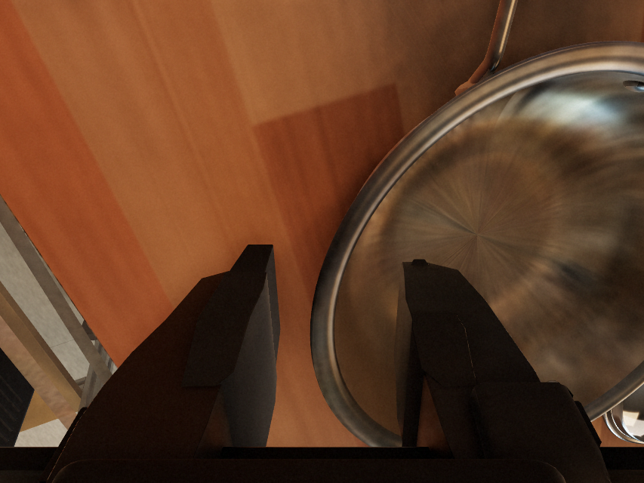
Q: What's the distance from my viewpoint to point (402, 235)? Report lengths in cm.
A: ~11.6 centimetres
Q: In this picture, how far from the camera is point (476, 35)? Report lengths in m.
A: ~0.098 metres
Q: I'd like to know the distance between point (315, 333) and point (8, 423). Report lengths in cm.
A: ~49.7 centimetres
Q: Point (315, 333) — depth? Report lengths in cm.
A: ~8.6 centimetres
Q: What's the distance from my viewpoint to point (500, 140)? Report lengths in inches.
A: ~4.3 inches
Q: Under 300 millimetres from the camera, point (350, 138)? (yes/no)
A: Yes
